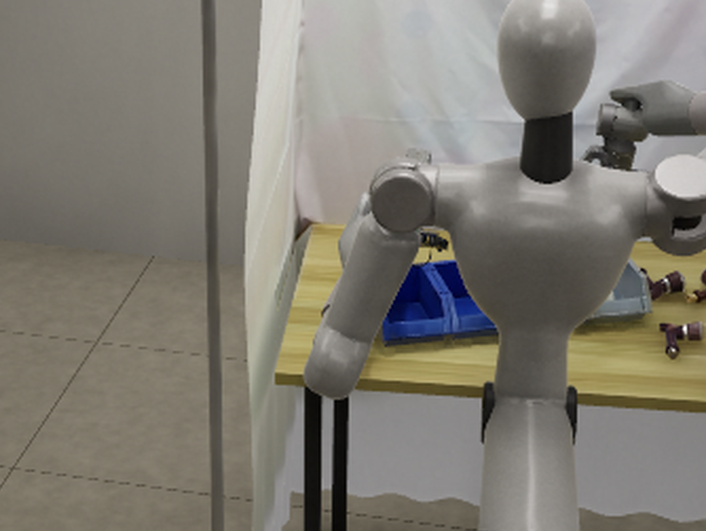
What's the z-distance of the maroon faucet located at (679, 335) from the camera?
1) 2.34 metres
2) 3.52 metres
2
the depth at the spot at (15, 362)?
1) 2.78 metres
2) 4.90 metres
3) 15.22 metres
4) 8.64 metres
2
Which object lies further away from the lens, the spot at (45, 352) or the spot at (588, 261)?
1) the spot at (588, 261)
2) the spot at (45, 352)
2
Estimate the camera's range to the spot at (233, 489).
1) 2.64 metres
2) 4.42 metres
2
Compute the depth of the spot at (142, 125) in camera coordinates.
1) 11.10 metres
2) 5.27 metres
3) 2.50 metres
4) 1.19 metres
2
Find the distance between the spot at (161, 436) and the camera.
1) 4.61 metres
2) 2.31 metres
1
